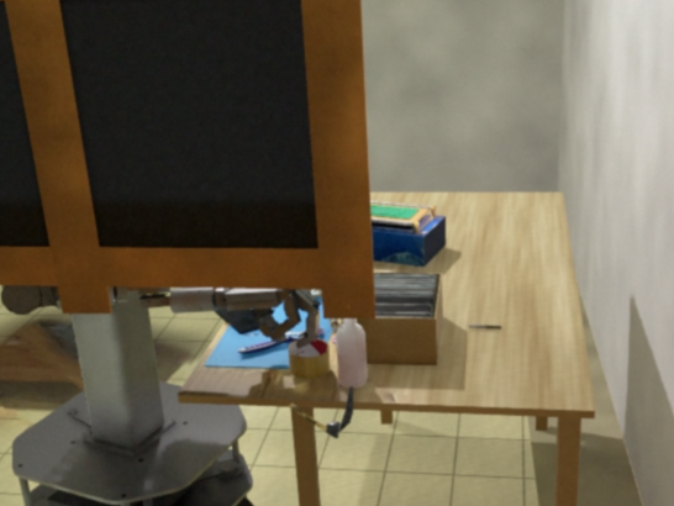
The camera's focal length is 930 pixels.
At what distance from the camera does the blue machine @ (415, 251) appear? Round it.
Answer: 2.3 metres
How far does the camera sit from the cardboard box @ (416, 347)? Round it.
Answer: 1.9 metres
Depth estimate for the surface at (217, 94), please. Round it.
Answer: 1.4 metres
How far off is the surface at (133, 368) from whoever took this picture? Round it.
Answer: 2.3 metres
